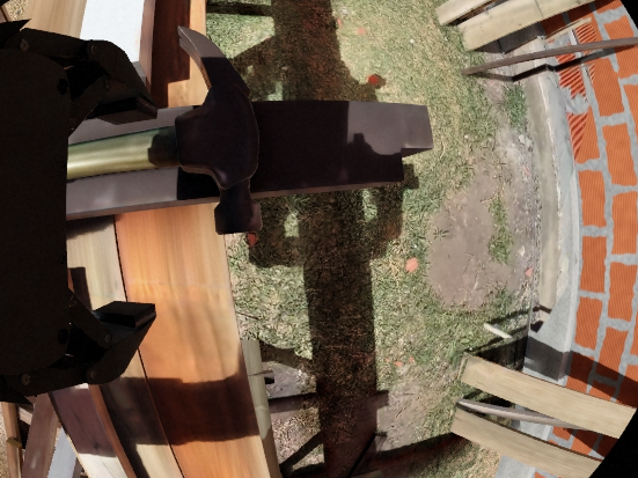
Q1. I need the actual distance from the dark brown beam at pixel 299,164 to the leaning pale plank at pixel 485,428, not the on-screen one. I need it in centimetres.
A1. Around 157.4 cm.

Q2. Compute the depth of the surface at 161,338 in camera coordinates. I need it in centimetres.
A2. Its depth is about 25.0 cm.

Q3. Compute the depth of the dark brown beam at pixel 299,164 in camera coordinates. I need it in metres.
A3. Its depth is about 0.210 m.

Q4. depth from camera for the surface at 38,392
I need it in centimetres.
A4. 5.7 cm, roughly.

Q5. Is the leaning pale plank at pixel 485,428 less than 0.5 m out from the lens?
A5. nope

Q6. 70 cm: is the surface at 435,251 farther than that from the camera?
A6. yep

